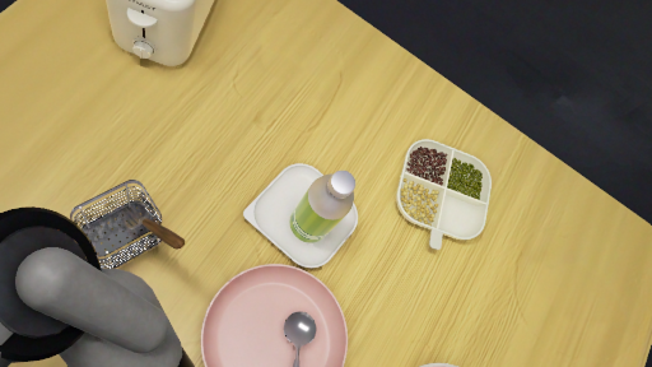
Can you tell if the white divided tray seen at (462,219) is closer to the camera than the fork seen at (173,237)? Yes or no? no
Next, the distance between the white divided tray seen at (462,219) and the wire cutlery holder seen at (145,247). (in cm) about 49.9 cm
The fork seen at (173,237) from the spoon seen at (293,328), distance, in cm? about 25.0 cm
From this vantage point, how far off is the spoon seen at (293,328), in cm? about 79.3 cm
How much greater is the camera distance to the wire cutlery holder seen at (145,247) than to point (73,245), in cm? about 43.6 cm
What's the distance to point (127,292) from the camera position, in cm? about 35.0 cm
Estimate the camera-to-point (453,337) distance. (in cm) about 85.8 cm
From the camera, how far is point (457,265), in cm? about 90.2 cm
